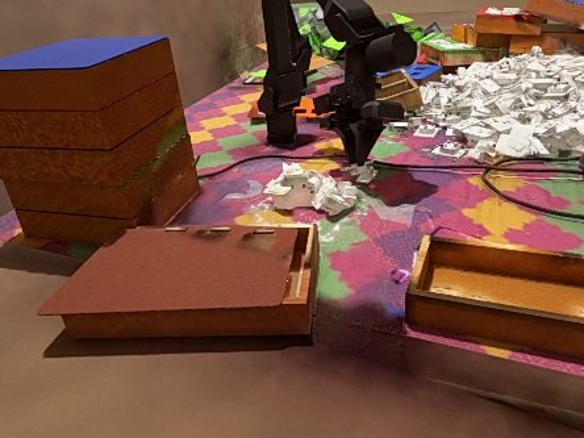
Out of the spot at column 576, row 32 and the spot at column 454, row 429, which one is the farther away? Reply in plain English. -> The spot at column 576, row 32 lies farther out.
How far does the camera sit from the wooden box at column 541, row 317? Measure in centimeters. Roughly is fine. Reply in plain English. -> The depth is 49 centimetres.
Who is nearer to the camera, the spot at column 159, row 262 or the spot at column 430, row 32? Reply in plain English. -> The spot at column 159, row 262.
